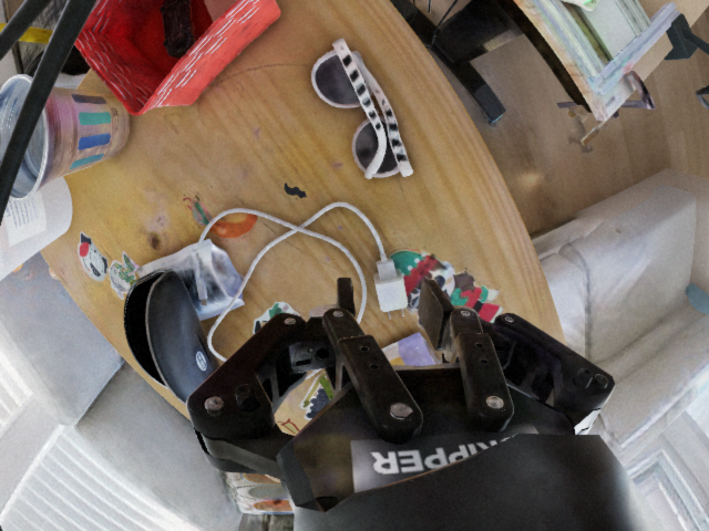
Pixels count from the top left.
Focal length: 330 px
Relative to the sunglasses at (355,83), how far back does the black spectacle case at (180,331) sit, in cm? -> 3.6 centimeters.
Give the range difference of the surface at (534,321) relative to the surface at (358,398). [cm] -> The surface at (534,321) is farther by 24.9 centimeters.
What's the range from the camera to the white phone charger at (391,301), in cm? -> 29.0 centimeters, roughly.
